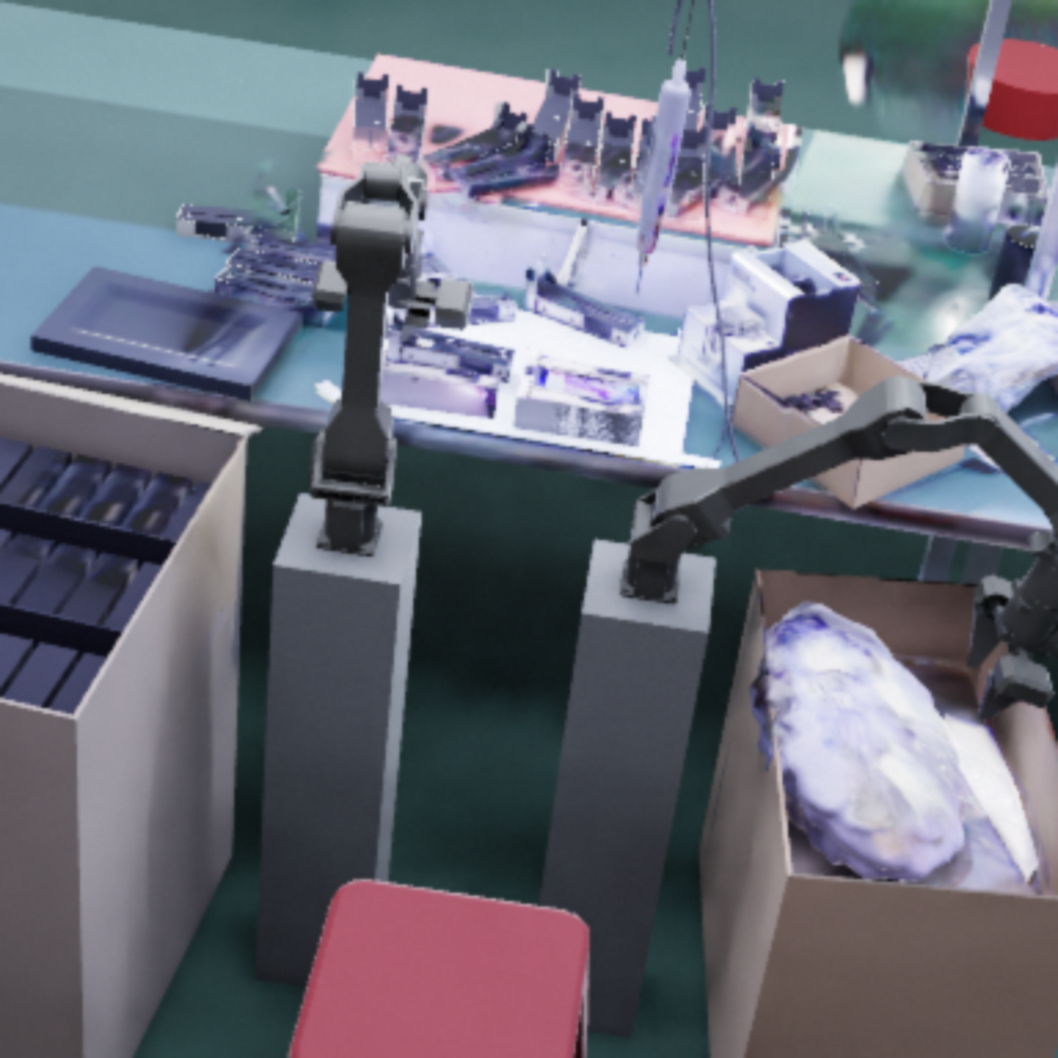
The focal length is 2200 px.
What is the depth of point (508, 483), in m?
3.74
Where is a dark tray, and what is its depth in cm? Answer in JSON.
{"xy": [125, 318], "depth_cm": 273.7}
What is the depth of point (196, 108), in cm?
326.4
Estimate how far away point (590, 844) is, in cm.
259.4
